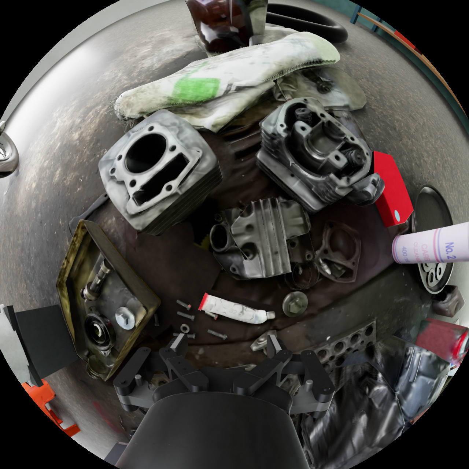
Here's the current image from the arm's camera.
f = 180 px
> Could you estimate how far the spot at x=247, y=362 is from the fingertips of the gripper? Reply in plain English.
I estimate 12.1 cm.
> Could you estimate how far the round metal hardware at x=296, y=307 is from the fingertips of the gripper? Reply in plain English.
I estimate 11.3 cm.
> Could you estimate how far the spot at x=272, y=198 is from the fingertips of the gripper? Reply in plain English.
I estimate 18.1 cm.
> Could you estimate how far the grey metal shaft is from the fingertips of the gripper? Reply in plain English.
I estimate 24.1 cm.
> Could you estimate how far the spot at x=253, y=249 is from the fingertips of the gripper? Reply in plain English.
I estimate 11.2 cm.
